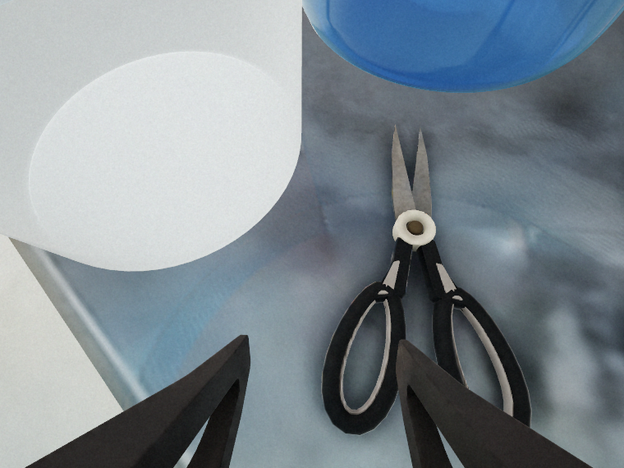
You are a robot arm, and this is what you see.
From where the picture was taken, the black handled scissors at 447,297 is about 17.8 cm away.
The camera sees the surface at 107,426 at a depth of 5.8 cm.
The 3D distance between the surface at 553,464 and the black handled scissors at 447,297 comes to 13.3 cm.
